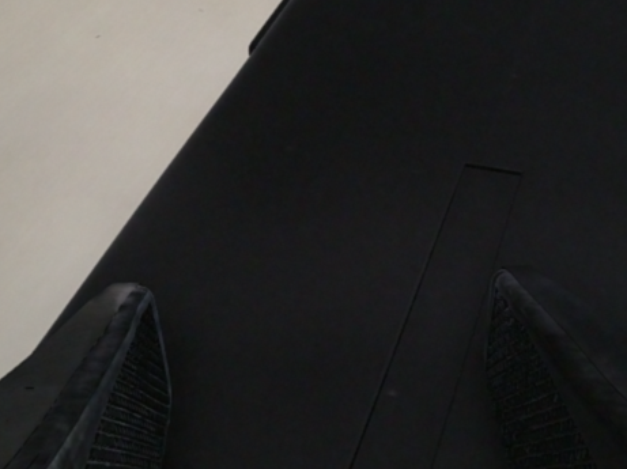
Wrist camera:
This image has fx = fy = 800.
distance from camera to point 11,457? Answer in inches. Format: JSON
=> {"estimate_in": 2.8}
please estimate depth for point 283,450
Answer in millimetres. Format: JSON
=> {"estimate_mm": 119}
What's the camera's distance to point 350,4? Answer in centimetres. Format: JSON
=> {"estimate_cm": 20.2}
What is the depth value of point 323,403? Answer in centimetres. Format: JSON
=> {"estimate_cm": 12.3}
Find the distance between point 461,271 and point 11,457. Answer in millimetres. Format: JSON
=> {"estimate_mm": 88}
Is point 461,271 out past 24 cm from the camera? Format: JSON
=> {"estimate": false}
